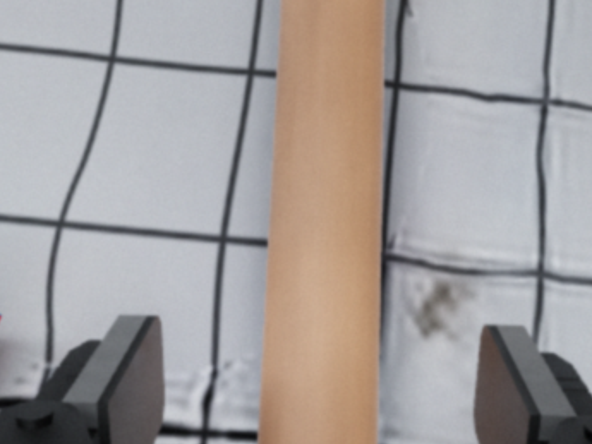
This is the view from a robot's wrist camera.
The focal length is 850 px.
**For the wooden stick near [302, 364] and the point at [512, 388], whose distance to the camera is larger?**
The wooden stick near [302, 364], it's more distant.

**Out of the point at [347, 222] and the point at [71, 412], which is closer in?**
The point at [71, 412], by the look of it.

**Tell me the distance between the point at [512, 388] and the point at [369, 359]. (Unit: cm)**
Around 5.7 centimeters, point to point.

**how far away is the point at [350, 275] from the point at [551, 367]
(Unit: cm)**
My estimate is 5.5 centimeters.

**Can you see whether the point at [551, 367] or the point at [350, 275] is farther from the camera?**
The point at [350, 275] is deeper.

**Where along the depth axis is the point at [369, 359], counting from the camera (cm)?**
Its depth is about 18.1 centimeters.

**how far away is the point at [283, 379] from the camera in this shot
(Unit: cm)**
Roughly 17.7 centimeters from the viewpoint.

